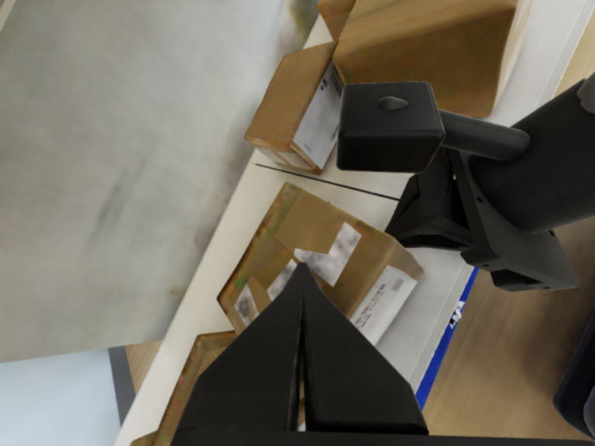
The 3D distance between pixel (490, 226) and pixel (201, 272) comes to 45.0 cm.
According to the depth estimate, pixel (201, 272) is 42.8 cm from the camera.
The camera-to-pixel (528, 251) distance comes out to 10.0 cm.
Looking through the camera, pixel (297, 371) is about 8.3 cm away.
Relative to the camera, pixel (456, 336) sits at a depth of 54.4 cm.
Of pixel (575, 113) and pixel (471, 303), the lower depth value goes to pixel (575, 113).
